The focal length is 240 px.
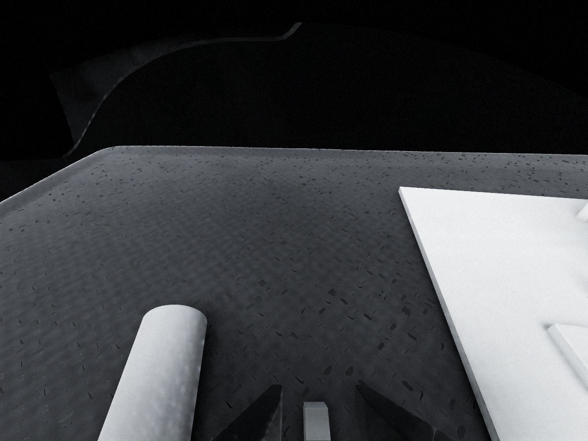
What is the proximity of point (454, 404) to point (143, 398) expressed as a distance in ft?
0.460

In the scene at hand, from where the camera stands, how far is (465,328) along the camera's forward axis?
0.140 metres

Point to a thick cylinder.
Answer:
(156,407)

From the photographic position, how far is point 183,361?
107 millimetres

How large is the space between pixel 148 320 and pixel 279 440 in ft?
0.270

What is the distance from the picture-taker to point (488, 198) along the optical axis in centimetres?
25.1

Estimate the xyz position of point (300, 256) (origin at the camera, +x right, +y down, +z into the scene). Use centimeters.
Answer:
(0.5, 2.9, 19.4)

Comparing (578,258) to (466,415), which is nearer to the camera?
(466,415)

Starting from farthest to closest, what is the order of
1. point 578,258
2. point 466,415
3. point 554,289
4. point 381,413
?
point 578,258 → point 554,289 → point 466,415 → point 381,413

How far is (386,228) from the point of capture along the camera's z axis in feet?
0.734

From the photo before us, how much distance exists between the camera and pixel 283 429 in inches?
4.30

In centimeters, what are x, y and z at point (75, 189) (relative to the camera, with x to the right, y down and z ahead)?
(-25.5, -3.7, 27.9)

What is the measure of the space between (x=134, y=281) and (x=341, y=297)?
14.9 cm

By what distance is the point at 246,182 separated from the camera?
0.289m

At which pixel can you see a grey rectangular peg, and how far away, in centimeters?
(315,432), 8.8 centimeters

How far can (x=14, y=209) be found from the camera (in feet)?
0.809

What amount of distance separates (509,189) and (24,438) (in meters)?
0.430

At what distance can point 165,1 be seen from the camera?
15 mm

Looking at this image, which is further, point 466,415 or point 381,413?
point 466,415
